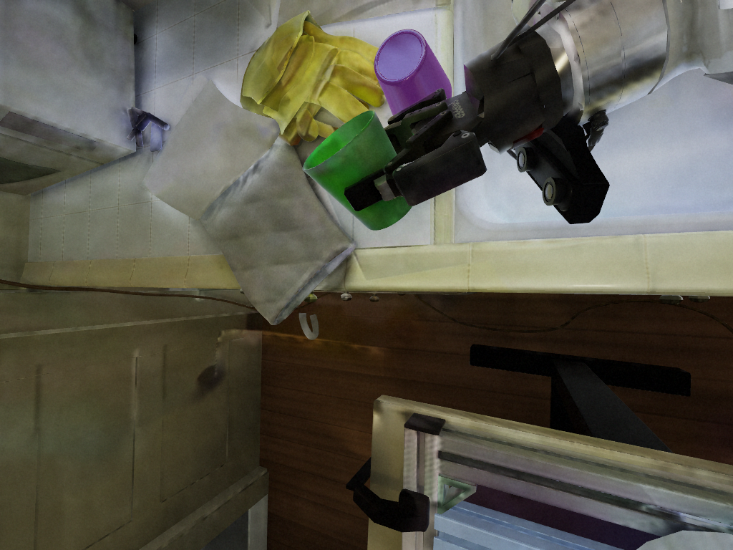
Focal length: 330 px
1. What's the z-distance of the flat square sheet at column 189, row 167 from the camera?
54.9 centimeters
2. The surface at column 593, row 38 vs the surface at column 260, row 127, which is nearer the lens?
The surface at column 593, row 38
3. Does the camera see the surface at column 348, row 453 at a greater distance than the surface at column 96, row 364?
Yes
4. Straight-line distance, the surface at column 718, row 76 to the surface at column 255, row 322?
167.1 centimeters
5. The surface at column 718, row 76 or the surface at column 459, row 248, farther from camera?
The surface at column 459, row 248
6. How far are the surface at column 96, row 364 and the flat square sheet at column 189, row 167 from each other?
85.3 centimeters
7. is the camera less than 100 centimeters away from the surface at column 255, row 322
No
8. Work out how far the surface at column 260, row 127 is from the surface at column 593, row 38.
40.0 centimeters
